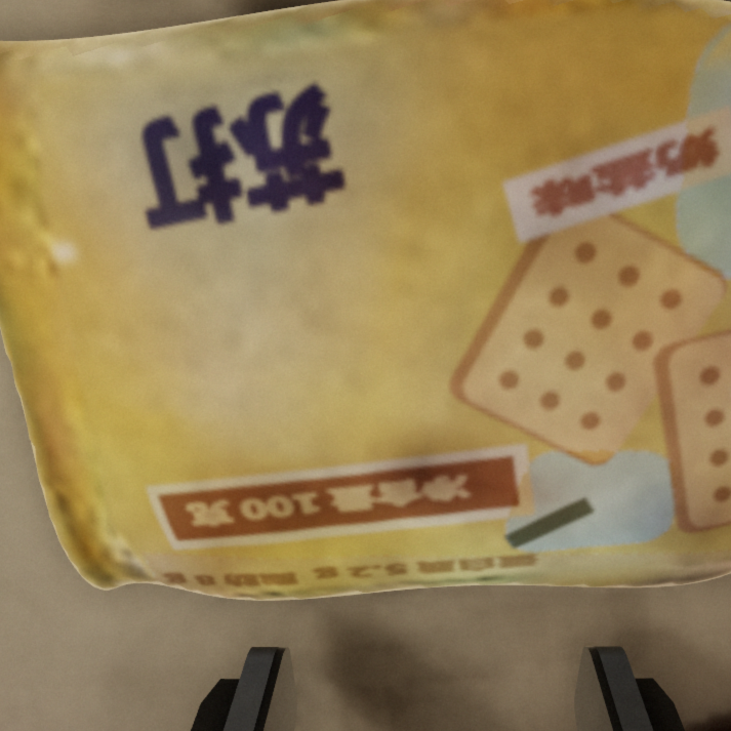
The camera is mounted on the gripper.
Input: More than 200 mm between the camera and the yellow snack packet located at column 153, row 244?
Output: Nope
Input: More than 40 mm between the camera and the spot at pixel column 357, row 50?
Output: Yep
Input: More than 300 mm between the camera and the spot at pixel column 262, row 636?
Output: Nope
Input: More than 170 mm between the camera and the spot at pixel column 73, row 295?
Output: Nope
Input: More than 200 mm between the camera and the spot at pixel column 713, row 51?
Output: Nope
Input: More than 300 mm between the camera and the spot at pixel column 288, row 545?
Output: Nope
